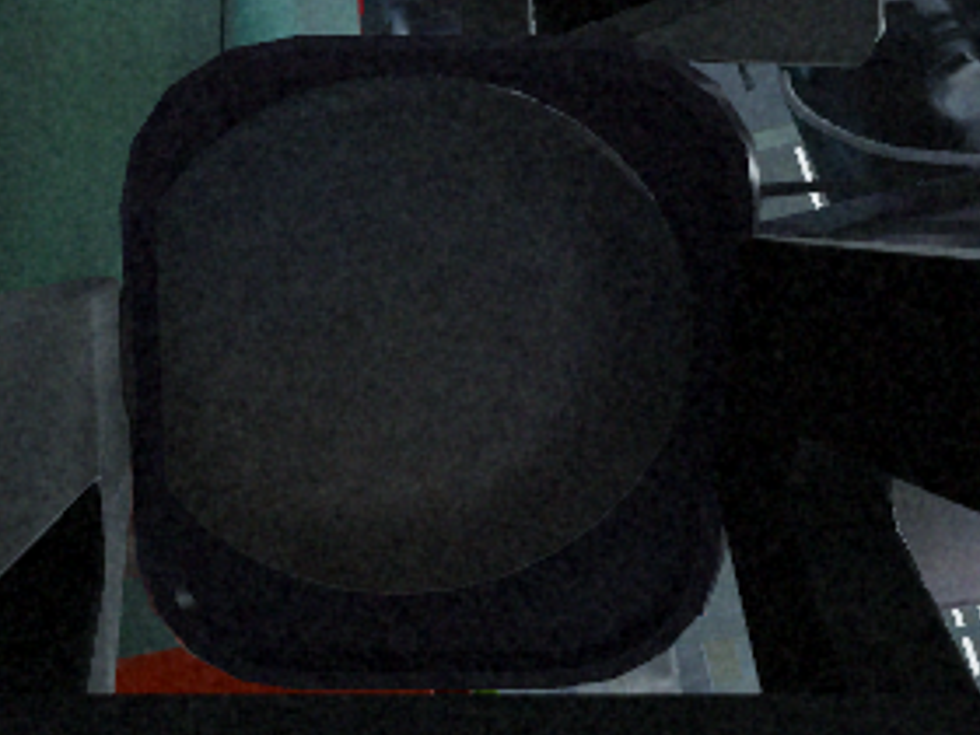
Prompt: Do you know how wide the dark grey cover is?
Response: Around 1.4 inches, I'd say.

